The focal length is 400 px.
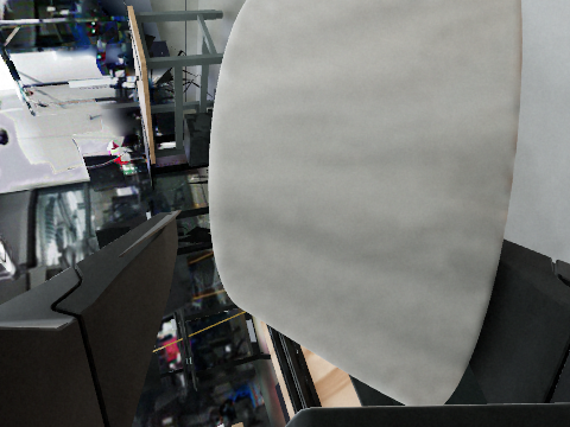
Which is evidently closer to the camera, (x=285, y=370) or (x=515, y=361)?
(x=515, y=361)

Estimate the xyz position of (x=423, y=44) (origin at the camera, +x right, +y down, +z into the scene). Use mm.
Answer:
(27, -33, 80)

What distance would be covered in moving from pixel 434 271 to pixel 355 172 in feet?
0.082

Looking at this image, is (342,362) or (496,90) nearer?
(496,90)

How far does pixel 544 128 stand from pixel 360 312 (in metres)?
0.118

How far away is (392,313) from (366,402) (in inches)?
12.63

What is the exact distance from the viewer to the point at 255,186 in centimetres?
9.9

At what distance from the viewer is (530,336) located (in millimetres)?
73

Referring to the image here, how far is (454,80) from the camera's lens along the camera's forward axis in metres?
0.076

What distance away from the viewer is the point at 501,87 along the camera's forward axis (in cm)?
7.3

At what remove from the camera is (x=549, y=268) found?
0.249 feet

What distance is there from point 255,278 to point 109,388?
0.165ft

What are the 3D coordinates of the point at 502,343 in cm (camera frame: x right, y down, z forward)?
(4.1, 2.4, 8.1)

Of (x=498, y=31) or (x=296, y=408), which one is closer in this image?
(x=498, y=31)

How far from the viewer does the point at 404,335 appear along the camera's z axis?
0.093 meters

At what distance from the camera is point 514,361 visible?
7.8 centimetres

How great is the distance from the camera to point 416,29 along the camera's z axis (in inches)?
3.19
